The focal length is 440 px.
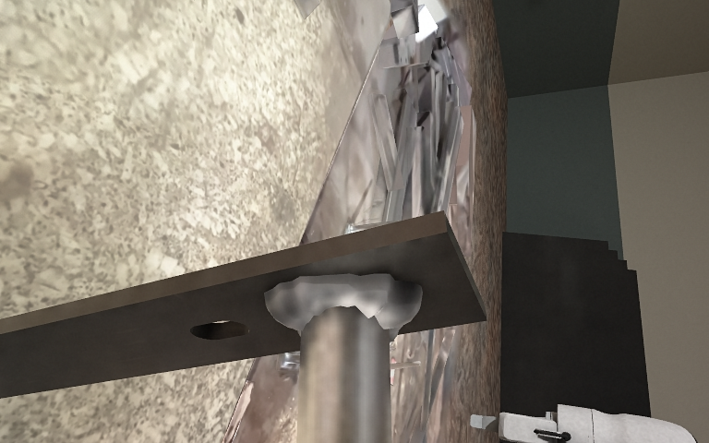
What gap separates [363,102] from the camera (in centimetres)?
129.6

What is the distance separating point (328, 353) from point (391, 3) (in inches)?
56.79

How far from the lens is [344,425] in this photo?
2.90 inches

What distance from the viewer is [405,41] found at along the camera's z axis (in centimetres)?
143.1

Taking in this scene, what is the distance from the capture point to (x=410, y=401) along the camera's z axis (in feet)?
5.184

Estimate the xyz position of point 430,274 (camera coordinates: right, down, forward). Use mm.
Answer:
(15, 10, 84)

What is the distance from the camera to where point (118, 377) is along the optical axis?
0.135 meters

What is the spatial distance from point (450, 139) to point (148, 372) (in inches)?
68.58

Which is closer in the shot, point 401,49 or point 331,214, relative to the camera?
point 331,214

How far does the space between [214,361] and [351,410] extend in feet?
0.204

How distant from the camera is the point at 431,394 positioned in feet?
4.586

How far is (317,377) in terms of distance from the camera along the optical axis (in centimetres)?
8.0

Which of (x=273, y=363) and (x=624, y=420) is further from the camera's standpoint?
(x=273, y=363)

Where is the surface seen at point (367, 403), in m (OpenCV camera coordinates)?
(0.002, 0.032, 0.077)

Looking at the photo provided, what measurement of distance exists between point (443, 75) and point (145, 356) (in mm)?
1901

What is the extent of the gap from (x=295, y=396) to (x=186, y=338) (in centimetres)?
86.4

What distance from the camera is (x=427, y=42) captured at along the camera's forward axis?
1.697m

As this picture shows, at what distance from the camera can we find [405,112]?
4.987ft

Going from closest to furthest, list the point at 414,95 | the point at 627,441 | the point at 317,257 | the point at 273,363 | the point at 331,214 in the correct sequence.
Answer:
1. the point at 317,257
2. the point at 627,441
3. the point at 273,363
4. the point at 331,214
5. the point at 414,95

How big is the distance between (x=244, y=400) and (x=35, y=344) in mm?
676

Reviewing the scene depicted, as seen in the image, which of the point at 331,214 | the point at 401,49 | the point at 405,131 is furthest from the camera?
the point at 405,131

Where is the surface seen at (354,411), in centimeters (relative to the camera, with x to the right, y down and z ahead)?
(0.0, 3.2, 7.5)

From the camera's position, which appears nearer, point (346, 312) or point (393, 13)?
point (346, 312)
